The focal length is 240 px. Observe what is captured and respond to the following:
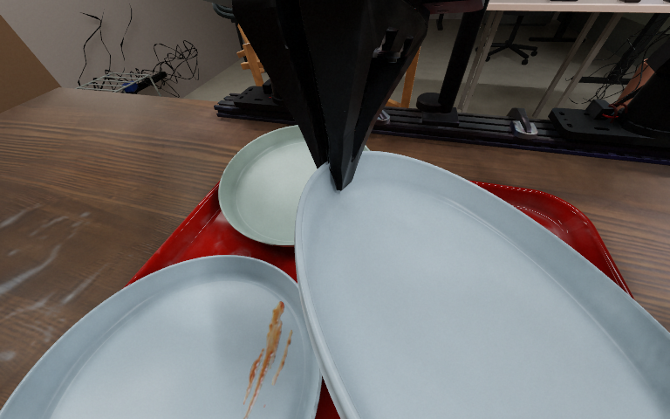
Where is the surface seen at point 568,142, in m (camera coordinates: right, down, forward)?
(0.319, -0.091, 0.334)

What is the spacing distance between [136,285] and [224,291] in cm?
6.9

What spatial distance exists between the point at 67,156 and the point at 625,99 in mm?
856

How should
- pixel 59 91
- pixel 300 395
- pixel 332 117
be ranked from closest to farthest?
pixel 332 117 < pixel 300 395 < pixel 59 91

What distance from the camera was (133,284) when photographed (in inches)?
7.96

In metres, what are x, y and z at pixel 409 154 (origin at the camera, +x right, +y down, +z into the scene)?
(0.110, -0.080, 0.359)

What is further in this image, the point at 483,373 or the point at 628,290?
the point at 628,290

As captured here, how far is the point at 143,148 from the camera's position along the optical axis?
39.5cm

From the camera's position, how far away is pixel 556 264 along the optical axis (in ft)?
0.506

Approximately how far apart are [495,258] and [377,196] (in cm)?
7.8

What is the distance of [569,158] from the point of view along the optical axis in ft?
1.119

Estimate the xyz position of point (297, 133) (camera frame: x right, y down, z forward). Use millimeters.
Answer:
(-52, -107, 341)

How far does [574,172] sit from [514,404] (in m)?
0.371

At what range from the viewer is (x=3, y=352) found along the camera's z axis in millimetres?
197

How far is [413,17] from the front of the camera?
0.286 ft

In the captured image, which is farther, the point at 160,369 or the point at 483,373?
the point at 160,369

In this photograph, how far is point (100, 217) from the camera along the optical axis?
0.295 m

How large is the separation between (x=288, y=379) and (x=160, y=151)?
1.282 feet

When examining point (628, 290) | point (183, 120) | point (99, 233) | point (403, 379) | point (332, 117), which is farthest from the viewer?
point (183, 120)

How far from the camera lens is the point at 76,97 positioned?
550 mm

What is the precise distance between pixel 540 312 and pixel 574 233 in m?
0.189

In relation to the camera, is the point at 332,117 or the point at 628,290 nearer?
the point at 332,117

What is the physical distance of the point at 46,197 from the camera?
1.059ft
